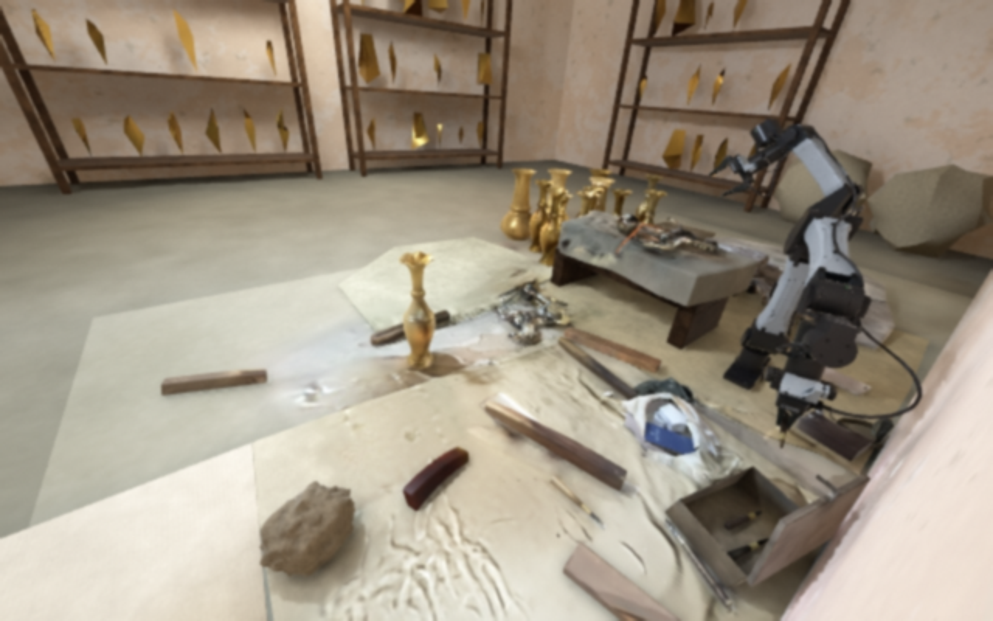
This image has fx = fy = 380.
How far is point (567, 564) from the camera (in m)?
0.586
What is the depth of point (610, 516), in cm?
67.6
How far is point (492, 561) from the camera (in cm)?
59.9
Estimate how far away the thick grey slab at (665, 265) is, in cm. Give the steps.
Actual size ≈ 60.7 cm
Endpoints: (560, 232), (745, 290)
Size in pixels = √((745 - 560)² + (290 - 232)²) = 194 px
Depth = focal length · actual size / size in pixels = 380 · 60.7 / 194 = 118.9 cm
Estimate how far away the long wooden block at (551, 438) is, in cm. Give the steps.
Actual size ≈ 30.7 cm
Endpoints: (488, 400), (623, 481)
Size in pixels = √((623 - 488)² + (481 - 400)²) = 157 px
Depth = focal length · actual size / size in pixels = 380 · 30.7 / 157 = 74.3 cm
